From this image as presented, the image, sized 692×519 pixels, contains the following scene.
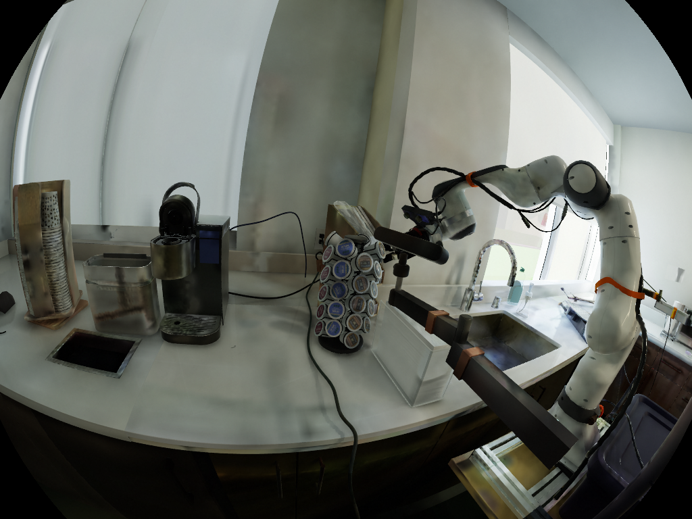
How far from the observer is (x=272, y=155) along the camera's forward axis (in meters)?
1.195

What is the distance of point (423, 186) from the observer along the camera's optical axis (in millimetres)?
1020

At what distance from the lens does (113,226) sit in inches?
41.98

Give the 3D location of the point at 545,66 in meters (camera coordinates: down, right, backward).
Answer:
(-1.281, 1.321, -1.043)

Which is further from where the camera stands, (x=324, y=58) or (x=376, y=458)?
(x=324, y=58)

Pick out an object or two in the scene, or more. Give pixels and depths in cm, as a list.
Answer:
- cup stand [66, 232]: 51.2 cm
- coffee machine [191, 291]: 70.9 cm
- bin [110, 275]: 52.5 cm
- clear rectangular container [412, 381]: 55.6 cm

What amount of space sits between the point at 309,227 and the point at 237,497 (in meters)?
1.223

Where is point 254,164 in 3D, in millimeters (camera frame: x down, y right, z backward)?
(-467, -450, -1182)

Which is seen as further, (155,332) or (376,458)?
(155,332)

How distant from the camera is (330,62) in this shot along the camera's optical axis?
111.9cm

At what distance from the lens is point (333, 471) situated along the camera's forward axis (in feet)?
1.711

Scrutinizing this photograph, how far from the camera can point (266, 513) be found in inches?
21.20

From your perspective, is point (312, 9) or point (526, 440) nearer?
point (526, 440)

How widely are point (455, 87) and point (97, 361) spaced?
5.773ft

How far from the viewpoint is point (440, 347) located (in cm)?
51.5

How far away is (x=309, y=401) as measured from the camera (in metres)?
0.540

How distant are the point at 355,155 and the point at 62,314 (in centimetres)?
148.0

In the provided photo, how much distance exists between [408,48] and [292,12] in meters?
0.714
